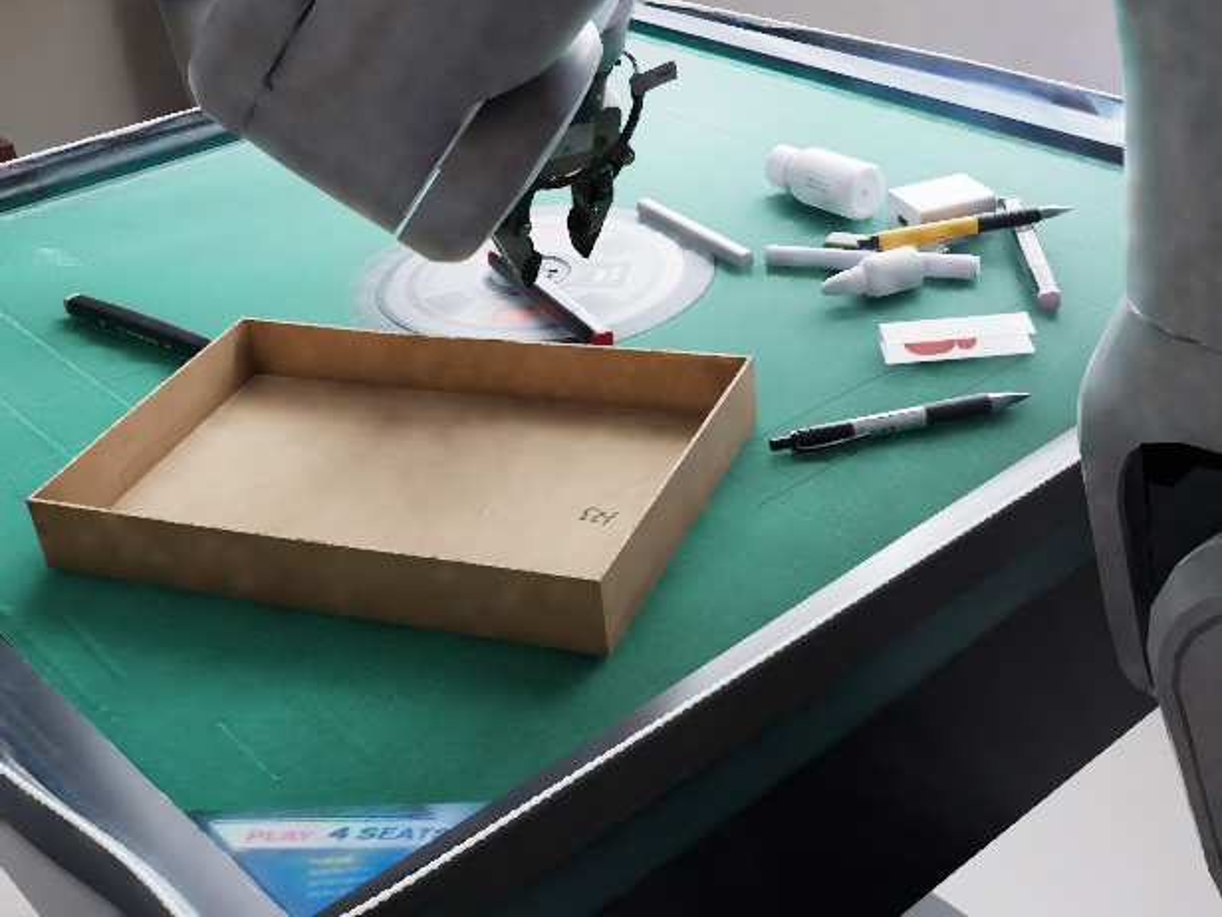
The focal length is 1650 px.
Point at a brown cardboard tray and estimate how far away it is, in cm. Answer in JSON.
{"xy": [596, 483], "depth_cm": 86.1}
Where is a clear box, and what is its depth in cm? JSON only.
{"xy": [919, 334], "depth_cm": 96.7}
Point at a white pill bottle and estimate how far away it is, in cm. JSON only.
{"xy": [816, 181], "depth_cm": 114.8}
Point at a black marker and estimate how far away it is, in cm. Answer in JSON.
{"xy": [131, 322], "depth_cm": 103.4}
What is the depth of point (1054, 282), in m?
1.014
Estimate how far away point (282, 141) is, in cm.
53.2
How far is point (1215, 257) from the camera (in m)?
0.576
